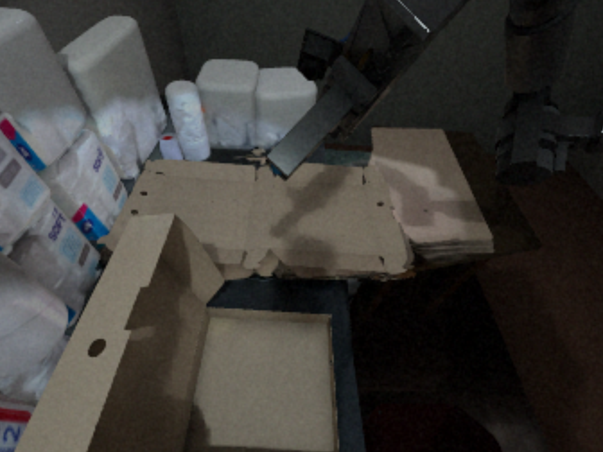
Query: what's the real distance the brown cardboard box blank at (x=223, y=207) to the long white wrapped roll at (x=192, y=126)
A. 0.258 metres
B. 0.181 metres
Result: A. 0.258 metres
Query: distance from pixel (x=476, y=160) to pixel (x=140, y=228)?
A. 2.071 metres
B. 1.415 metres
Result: B. 1.415 metres
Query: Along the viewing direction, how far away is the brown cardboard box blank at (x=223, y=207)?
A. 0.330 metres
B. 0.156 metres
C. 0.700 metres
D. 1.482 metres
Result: C. 0.700 metres
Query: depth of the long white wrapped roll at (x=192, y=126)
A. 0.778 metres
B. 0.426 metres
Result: A. 0.778 metres
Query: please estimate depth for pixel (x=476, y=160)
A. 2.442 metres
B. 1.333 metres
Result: B. 1.333 metres
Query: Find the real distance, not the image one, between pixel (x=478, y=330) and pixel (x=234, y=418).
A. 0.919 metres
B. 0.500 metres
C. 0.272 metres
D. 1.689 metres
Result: D. 1.689 metres
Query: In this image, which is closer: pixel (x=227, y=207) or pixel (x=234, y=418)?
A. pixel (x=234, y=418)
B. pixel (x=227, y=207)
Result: A. pixel (x=234, y=418)
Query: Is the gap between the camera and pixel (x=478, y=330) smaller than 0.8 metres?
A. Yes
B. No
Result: B. No
